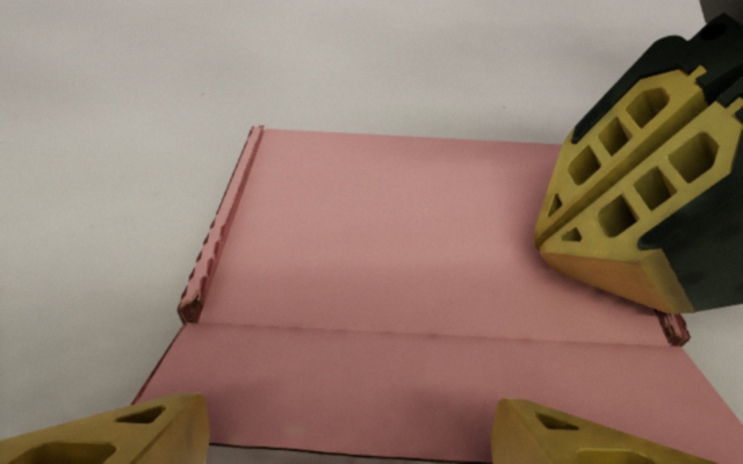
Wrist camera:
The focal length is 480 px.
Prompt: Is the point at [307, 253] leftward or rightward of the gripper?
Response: left

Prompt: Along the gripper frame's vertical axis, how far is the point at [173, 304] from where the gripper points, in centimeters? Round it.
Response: down by 4

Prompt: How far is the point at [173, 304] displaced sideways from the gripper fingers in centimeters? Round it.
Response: left by 8

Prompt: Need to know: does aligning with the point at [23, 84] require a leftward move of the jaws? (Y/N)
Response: Y.

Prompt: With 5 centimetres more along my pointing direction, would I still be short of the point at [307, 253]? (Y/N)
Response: Y.

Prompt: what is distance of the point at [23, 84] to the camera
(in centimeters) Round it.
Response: 31

